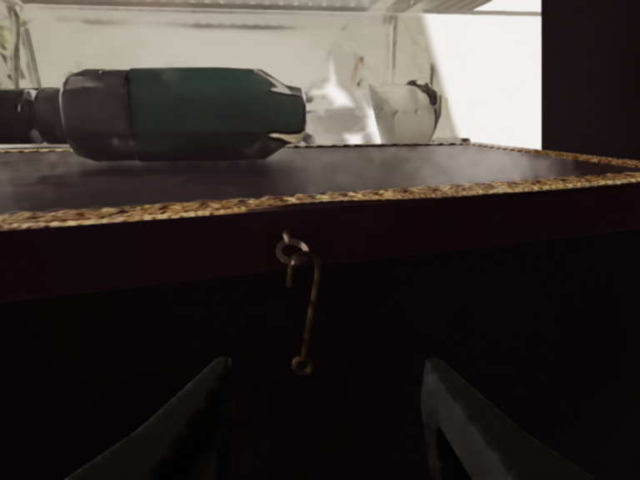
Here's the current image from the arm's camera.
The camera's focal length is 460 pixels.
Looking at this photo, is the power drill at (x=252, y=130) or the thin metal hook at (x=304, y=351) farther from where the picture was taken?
The power drill sits farther back.
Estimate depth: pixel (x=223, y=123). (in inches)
Around 12.6 in.
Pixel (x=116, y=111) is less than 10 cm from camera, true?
No
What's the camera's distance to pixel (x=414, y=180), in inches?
Looks like 9.8 in.
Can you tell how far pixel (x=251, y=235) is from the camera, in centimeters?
Roughly 17.5 cm.
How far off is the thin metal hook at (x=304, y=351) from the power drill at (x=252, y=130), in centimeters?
Close to 19.5 cm.
